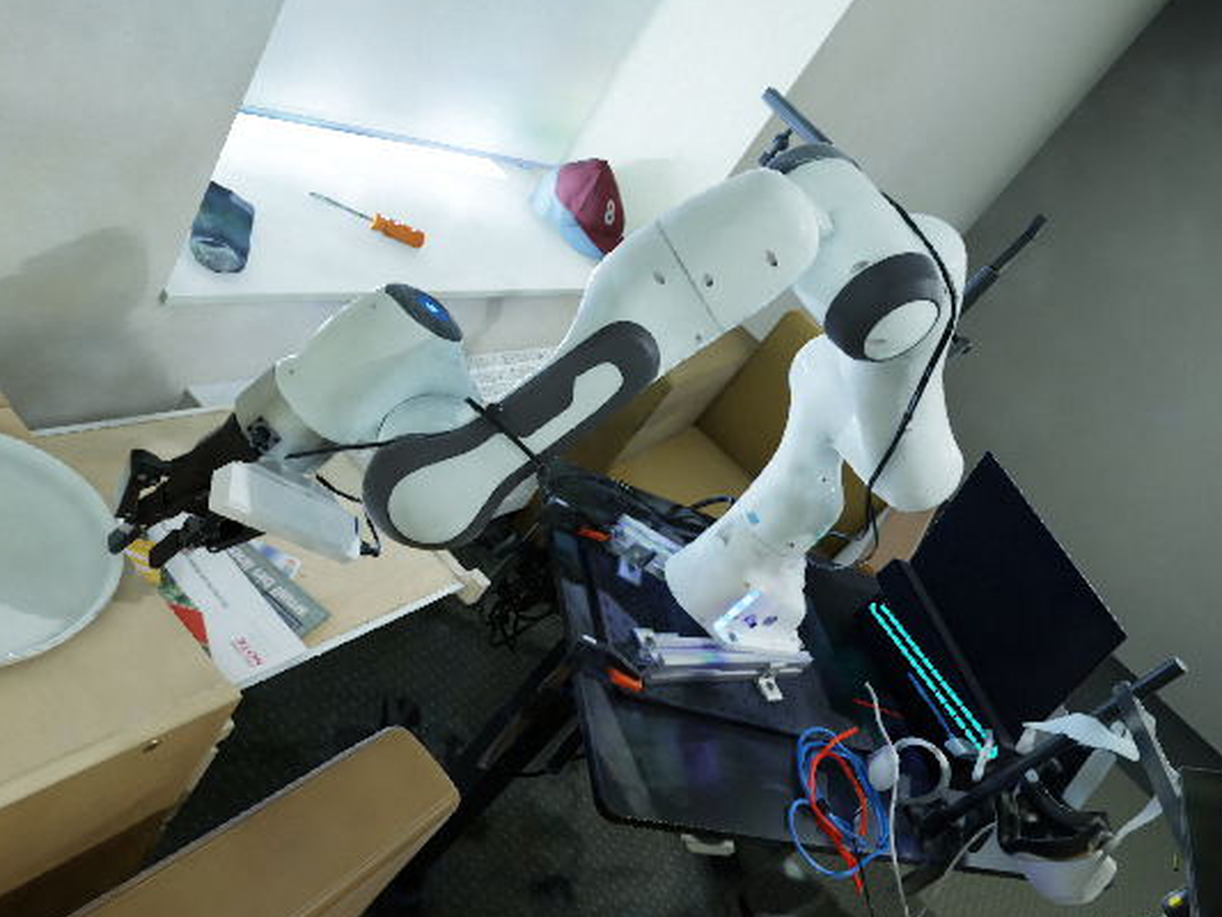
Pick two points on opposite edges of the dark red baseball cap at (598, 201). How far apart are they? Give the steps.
Physical size ~ 18.7 cm
Endpoints: (568, 163), (623, 233)
Apparent size = sqrt((623 - 568)**2 + (233 - 163)**2) = 89 px
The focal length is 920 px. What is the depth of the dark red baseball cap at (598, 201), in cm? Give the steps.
Depth = focal length * physical size / apparent size = 920 * 18.7 / 89 = 193.3 cm
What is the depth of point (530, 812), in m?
1.850
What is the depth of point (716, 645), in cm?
120.1
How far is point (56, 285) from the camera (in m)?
0.961
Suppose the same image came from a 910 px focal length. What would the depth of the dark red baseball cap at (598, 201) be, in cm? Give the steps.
Depth = focal length * physical size / apparent size = 910 * 18.7 / 89 = 191.2 cm
